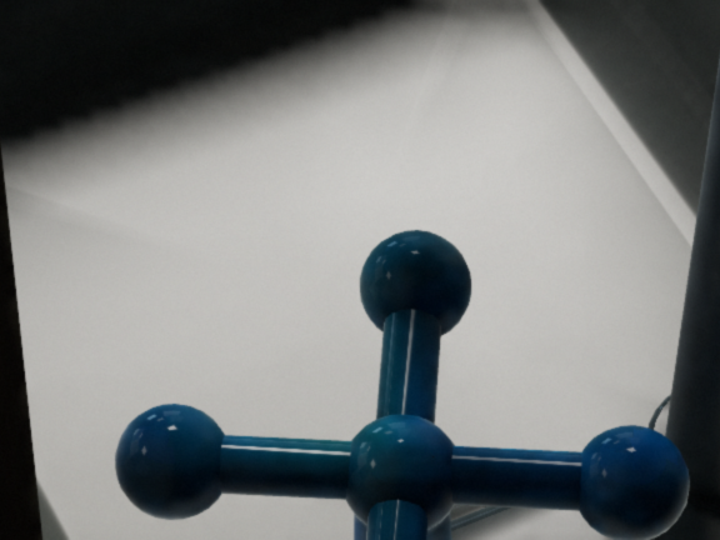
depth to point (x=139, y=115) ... 0.56 m
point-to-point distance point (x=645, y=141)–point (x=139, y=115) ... 0.08 m
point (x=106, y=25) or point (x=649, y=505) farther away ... point (x=106, y=25)
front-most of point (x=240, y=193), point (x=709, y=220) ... point (x=709, y=220)
